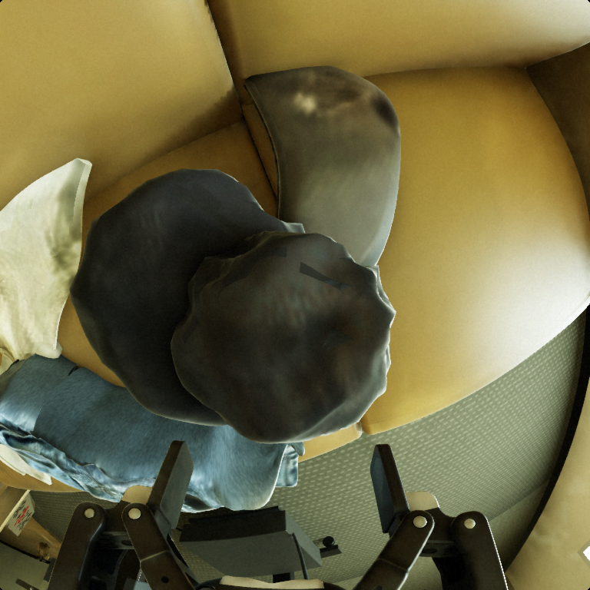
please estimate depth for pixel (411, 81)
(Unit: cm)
The camera is 29.7 cm from pixel (411, 81).
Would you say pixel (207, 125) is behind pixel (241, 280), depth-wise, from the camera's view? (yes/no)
yes
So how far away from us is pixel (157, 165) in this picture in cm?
The depth is 32.3 cm.
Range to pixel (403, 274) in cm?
The camera is 31.8 cm from pixel (403, 274).
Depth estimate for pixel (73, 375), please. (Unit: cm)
Maybe 29.0 cm.
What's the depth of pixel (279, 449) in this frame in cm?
31.5 cm.
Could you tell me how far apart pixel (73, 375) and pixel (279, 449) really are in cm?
Roughly 28.8 cm.
